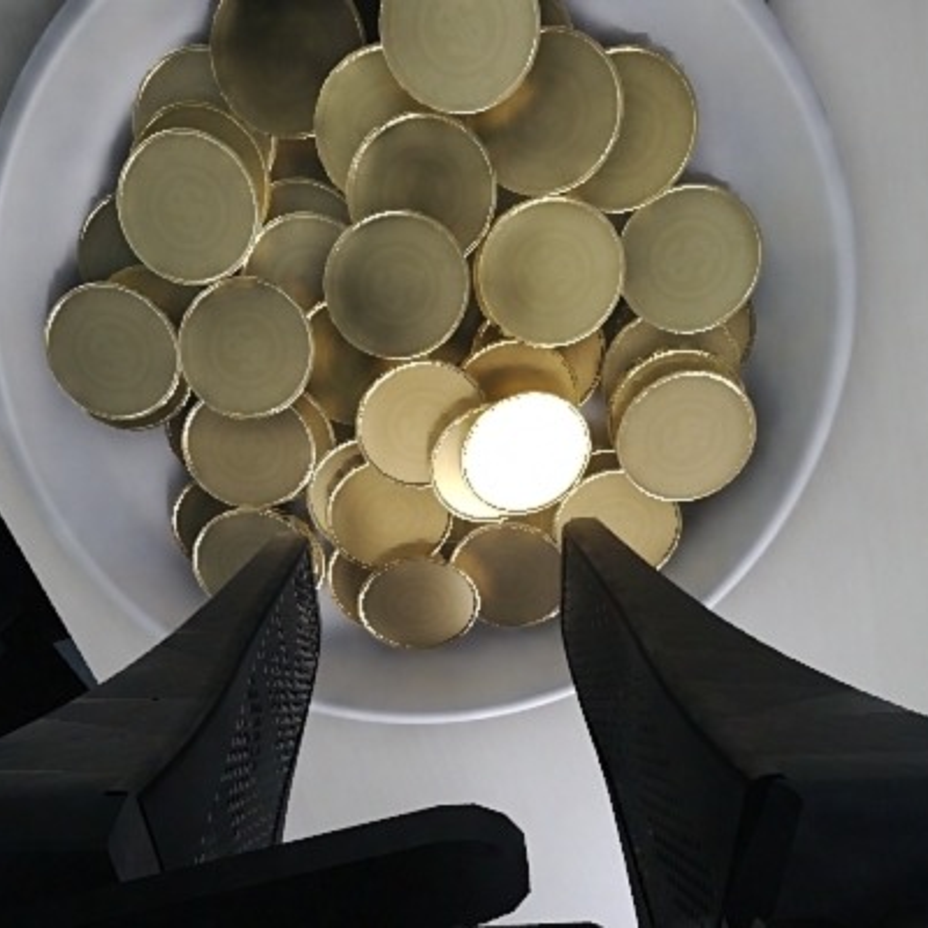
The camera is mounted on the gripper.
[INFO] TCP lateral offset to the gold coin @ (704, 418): 6.6 centimetres right.
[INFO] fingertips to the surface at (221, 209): 9.7 centimetres.
